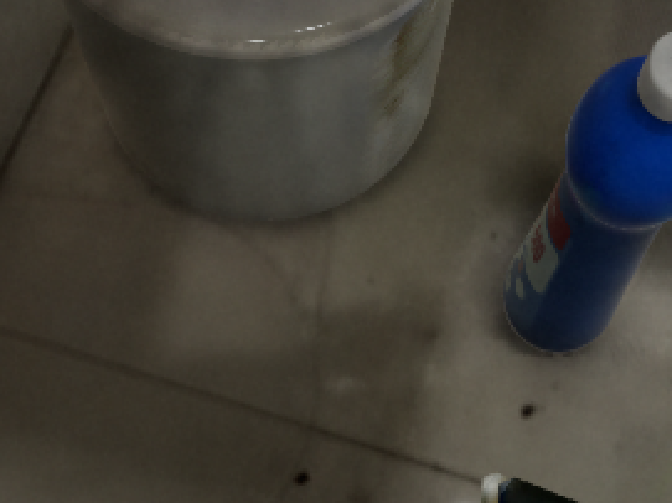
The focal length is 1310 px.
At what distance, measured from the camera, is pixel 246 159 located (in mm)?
654

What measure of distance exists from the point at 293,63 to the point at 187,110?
7.7 cm

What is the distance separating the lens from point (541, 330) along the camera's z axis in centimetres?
69.3

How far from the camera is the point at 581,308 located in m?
0.655

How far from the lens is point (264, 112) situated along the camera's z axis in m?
0.597

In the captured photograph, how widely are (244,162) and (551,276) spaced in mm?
163

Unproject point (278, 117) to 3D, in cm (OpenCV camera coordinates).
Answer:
(-2.6, -6.2, 60.4)

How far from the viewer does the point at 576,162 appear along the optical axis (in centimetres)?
53.8

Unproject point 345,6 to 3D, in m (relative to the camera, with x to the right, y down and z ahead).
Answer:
(0.004, -0.101, 0.536)

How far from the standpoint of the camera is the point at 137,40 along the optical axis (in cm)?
55.6

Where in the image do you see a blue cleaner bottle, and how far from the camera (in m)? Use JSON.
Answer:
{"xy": [581, 296], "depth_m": 0.641}

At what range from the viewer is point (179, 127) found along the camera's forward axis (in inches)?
24.92

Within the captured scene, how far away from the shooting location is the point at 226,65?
1.809ft
